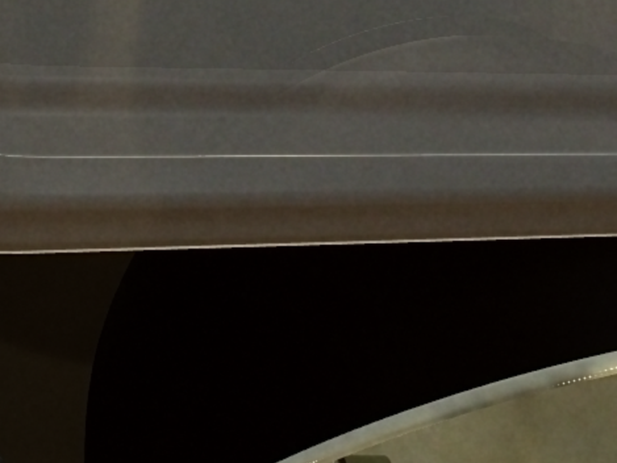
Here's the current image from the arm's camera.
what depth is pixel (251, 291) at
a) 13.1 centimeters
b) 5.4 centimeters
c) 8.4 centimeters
a
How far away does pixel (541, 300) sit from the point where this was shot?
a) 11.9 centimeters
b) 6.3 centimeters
a
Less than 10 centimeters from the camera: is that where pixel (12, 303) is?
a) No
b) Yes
a
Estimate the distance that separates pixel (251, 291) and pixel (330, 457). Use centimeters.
2.1 centimeters
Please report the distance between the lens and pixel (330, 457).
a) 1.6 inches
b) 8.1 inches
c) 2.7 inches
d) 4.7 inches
d
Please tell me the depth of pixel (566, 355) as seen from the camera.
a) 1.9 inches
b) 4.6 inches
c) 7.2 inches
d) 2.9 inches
b
